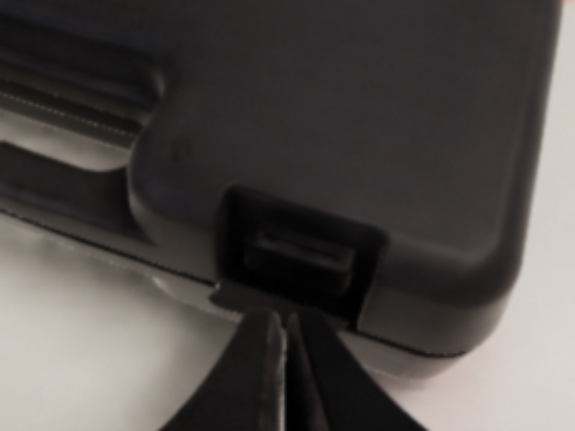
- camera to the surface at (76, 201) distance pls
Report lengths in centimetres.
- 14.8 cm.
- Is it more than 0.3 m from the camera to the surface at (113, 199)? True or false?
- False.
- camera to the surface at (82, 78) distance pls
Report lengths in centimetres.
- 16.9 cm.
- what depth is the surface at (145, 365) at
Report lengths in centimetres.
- 17.0 cm.
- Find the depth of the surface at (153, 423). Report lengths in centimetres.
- 16.3 cm.
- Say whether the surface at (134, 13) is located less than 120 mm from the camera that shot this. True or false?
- False.
